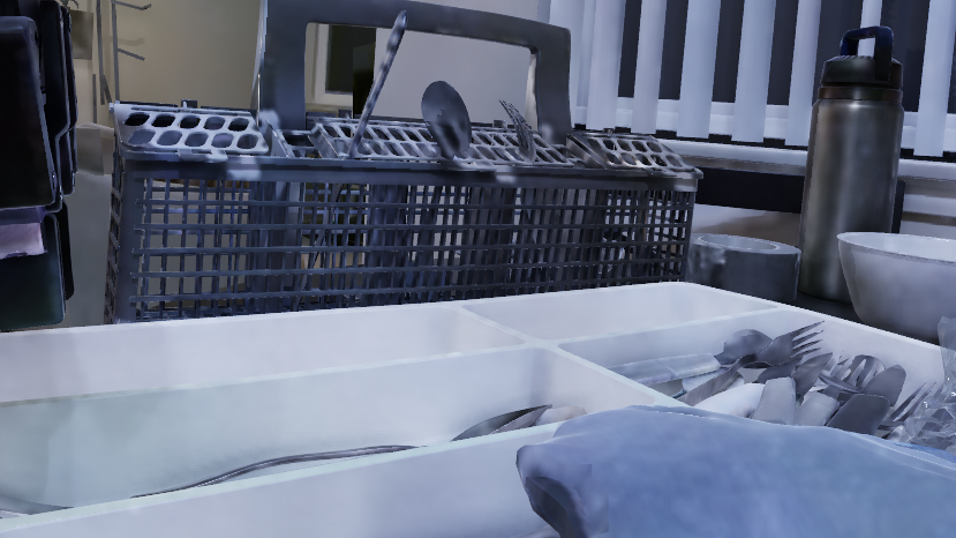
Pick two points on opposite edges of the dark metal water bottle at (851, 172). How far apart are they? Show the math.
Physical size ≈ 27.9 cm
Endpoints: (837, 302), (867, 26)
Apparent size = √((867 − 837)² + (302 − 26)²) = 278 px
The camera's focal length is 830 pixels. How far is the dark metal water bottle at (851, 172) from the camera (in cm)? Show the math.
Distance from the camera = focal length × physical size / apparent size = 830 × 27.9 / 278 = 83.3 cm
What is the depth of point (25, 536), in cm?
22.2
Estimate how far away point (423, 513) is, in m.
0.29
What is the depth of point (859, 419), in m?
0.38
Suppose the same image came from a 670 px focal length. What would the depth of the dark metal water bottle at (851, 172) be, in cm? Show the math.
Distance from the camera = focal length × physical size / apparent size = 670 × 27.9 / 278 = 67.2 cm
